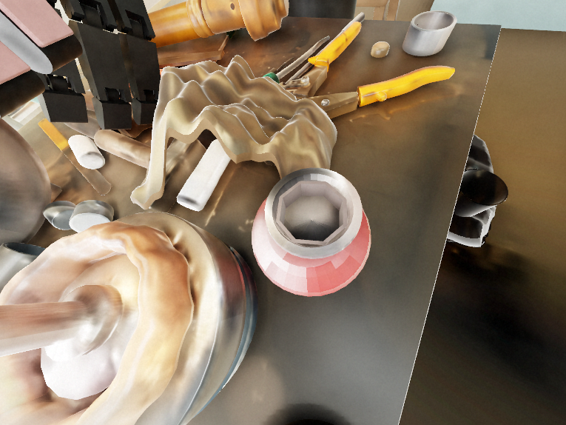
Question: Can you tell how far the metal sleeve @ (x=432, y=32) is from the camera?
Answer: 20.6 centimetres.

Question: So how far away from us is the point at (x=330, y=34) in this picture?
Answer: 28.3 centimetres.

Question: Tell me the distance from the viewpoint to the brown cloth rag @ (x=277, y=118).
Answer: 17.6 centimetres.

Question: What is the distance between the camera and the point at (x=129, y=73)?
Answer: 19.1 centimetres.

Question: Which is the more distant of the point at (x=266, y=393) and the orange handled cutters @ (x=305, y=89)?
Answer: The orange handled cutters @ (x=305, y=89).

Question: What is the distance between the camera and the point at (x=280, y=272)?
Answer: 8.0 centimetres.

